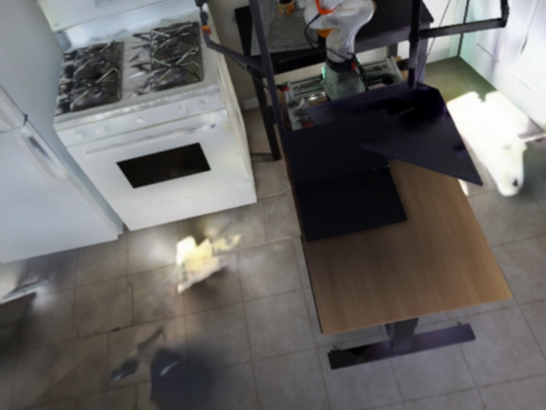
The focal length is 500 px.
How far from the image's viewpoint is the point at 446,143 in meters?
1.798

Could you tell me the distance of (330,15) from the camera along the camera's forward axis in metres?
1.860

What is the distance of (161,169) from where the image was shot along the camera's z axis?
2447mm

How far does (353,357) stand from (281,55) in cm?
143.5

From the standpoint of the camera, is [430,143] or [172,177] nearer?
[430,143]

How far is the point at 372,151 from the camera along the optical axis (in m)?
1.848

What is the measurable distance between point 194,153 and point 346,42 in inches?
34.75

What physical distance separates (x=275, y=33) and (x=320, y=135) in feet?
3.014

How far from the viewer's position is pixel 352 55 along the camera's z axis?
2.046 m

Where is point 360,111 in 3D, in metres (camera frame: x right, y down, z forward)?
(0.336, -0.364, 1.950)

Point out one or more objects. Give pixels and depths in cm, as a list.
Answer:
- black rectangular slab [332,174]: 193.6 cm

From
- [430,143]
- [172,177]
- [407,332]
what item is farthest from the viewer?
[172,177]

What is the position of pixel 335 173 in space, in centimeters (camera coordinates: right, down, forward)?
(23.9, -12.1, 193.5)

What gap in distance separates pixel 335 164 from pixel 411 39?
0.513 meters

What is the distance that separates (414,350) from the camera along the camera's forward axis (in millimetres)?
2160

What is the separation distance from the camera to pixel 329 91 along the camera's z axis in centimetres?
214.4

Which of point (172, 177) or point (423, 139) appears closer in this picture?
point (423, 139)

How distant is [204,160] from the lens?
8.026 ft
